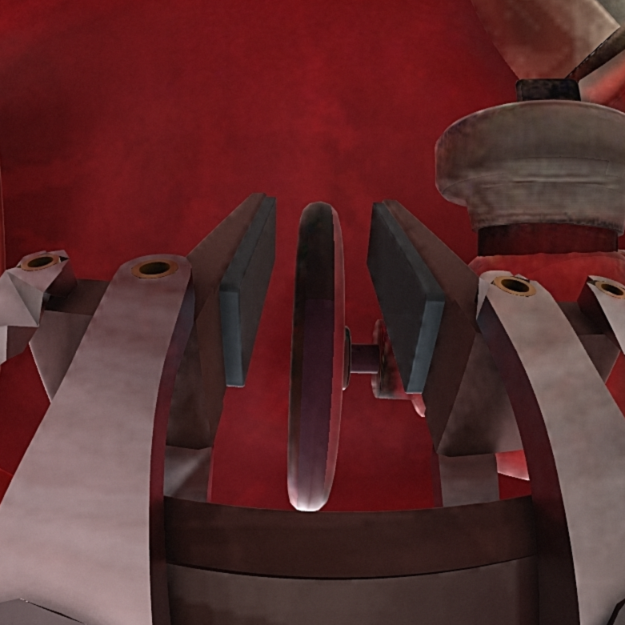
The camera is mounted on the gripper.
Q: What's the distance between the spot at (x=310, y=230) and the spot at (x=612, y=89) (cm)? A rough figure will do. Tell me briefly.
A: Straight line: 20 centimeters.
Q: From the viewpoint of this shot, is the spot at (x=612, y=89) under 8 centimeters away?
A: Nope
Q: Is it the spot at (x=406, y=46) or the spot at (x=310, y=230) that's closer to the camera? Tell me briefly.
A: The spot at (x=310, y=230) is closest.
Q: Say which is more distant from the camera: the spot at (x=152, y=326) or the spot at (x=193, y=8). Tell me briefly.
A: I'd go with the spot at (x=193, y=8).
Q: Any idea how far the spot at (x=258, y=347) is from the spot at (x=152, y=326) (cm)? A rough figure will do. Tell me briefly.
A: ~24 centimeters
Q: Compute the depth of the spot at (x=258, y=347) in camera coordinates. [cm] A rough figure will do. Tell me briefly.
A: Close to 27 centimeters.
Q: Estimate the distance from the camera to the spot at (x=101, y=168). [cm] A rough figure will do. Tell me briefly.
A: I'd say 26 centimeters.
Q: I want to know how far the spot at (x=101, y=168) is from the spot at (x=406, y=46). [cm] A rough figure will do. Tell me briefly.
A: ~27 centimeters
